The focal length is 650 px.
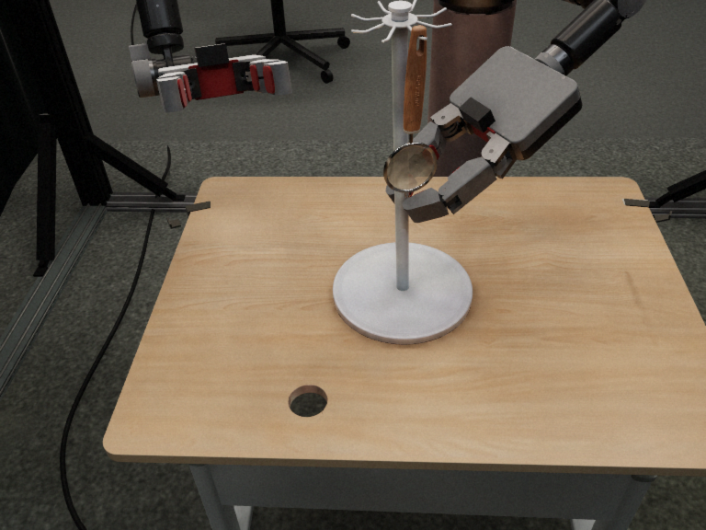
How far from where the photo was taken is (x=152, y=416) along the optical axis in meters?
0.83

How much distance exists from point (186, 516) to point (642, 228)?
3.476 feet

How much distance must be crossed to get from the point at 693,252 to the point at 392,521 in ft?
4.08

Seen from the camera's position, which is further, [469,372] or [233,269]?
[233,269]

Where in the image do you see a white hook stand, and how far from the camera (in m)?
(433, 297), 0.962 m

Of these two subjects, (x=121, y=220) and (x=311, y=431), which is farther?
(x=121, y=220)

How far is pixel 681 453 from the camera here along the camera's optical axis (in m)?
0.77

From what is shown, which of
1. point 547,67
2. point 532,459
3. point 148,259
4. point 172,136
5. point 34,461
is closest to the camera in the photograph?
point 532,459

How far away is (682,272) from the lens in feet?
6.20

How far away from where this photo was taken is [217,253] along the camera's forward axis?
1.07 metres

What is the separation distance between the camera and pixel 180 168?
2379 millimetres

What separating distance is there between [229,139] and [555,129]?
1.86m

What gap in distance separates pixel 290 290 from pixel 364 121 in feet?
5.61

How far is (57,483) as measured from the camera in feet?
4.74

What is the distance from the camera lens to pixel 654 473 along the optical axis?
2.514 feet

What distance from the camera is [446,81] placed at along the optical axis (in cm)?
130.5

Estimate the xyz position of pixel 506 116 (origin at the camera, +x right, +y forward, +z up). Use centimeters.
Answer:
(20.0, 84.8, 19.2)

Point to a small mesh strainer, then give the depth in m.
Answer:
(404, 161), 0.822 m

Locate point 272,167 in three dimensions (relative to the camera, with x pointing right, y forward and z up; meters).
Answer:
(-0.291, 2.365, 0.350)
